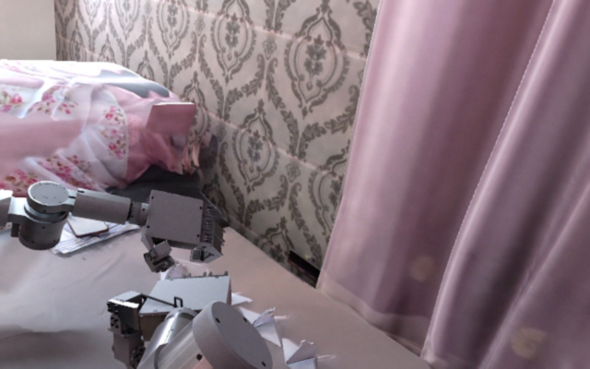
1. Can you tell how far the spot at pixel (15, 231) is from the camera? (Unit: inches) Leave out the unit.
29.2
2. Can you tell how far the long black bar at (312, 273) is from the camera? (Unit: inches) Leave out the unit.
49.5
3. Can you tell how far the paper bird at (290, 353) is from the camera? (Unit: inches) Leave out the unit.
33.7
